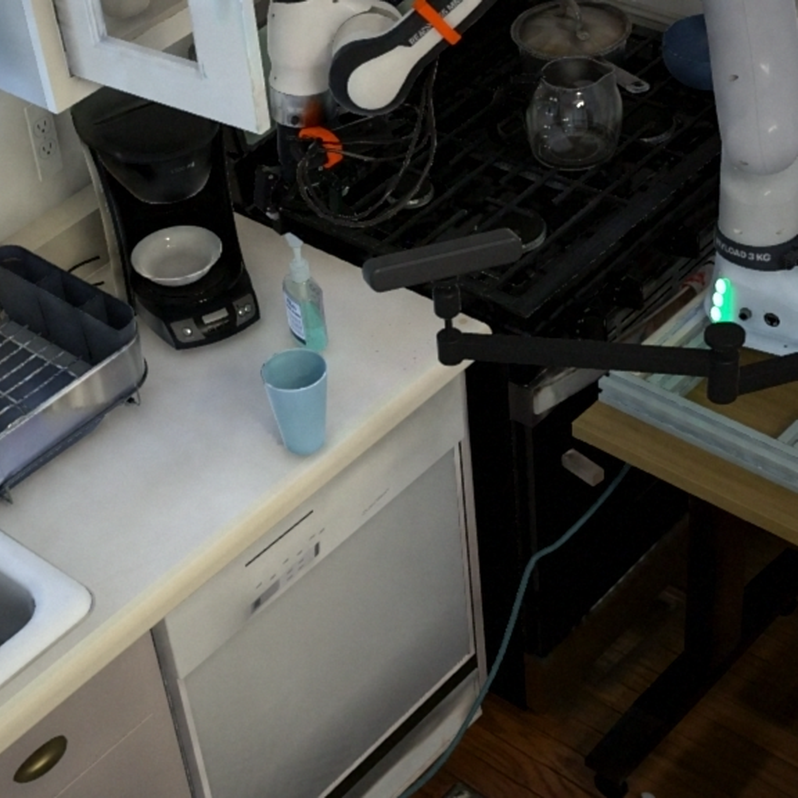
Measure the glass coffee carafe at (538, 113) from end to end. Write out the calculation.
Physical size ≈ 20.7 cm
Endpoints: (487, 113), (623, 113)
Apparent size = 623 - 487 = 136 px
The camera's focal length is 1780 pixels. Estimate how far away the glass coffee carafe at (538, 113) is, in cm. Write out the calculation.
Distance = focal length * physical size / apparent size = 1780 * 20.7 / 136 = 270.9 cm
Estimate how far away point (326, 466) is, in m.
2.397
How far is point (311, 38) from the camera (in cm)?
224.3
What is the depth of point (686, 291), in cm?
276.2
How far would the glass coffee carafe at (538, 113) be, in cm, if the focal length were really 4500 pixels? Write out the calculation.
Distance = focal length * physical size / apparent size = 4500 * 20.7 / 136 = 684.9 cm
